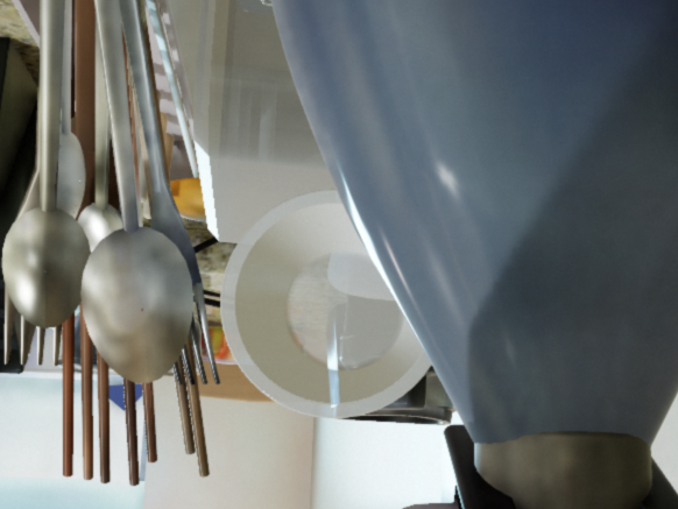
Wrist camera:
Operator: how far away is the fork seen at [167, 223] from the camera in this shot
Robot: 38.0cm.
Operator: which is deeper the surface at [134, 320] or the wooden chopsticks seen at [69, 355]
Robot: The wooden chopsticks seen at [69, 355].
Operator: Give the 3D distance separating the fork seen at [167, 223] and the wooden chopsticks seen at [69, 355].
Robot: 11.5cm.
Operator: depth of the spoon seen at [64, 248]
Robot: 36.3cm.
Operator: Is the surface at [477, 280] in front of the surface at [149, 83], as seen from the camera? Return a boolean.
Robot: True
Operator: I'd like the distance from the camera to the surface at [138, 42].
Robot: 36.5cm.
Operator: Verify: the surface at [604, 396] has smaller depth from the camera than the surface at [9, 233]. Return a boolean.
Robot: True
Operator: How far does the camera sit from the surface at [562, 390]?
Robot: 13.4cm.
